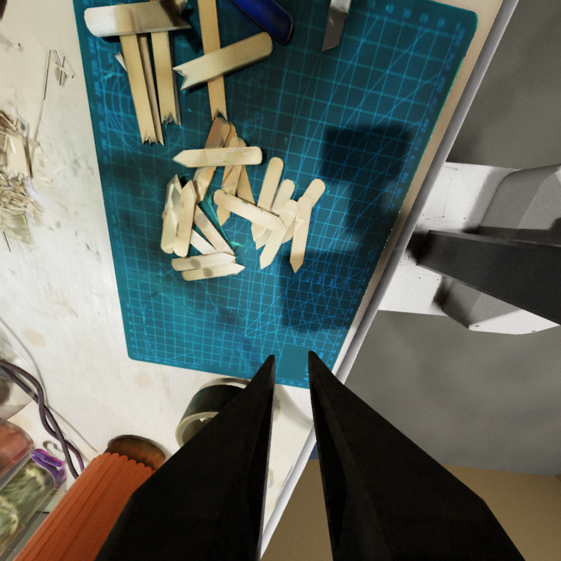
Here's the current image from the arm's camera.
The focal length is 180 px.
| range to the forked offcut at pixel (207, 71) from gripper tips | 18 centimetres. |
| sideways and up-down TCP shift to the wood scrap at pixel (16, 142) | 20 centimetres left / 13 centimetres up. |
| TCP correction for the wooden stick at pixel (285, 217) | 0 centimetres left / 8 centimetres up. |
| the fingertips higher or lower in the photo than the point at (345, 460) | Higher. |
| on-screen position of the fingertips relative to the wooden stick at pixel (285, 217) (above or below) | Below. |
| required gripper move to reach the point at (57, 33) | 14 centimetres left / 19 centimetres up / 6 centimetres forward. |
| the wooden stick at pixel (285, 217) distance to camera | 13 centimetres. |
